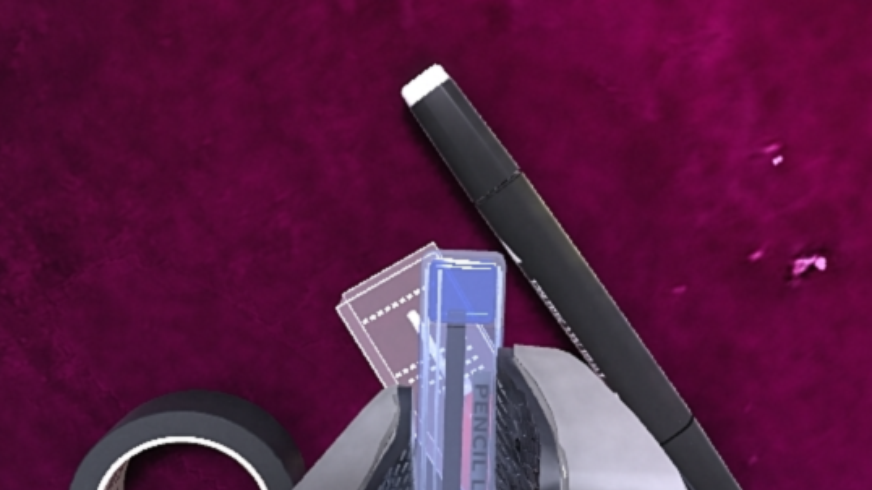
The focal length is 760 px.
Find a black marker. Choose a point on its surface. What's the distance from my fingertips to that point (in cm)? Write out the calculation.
Where the fingertips would meet: at (457, 391), depth ≈ 14.2 cm
Black marker: at (577, 284), depth ≈ 19.5 cm
Ahead = object depth - fingertip depth = 19.5 - 14.2 = 5.3 cm
Right of the fingertips ≈ 2.9 cm
Down from the fingertips ≈ -1.9 cm
Straight-line distance = √(ahead² + right² + down²) = √(5.3² + 2.9² + (-1.9)²) = 6.3 cm
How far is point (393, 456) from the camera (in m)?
0.117
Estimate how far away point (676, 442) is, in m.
0.205
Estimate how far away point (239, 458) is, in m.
0.193
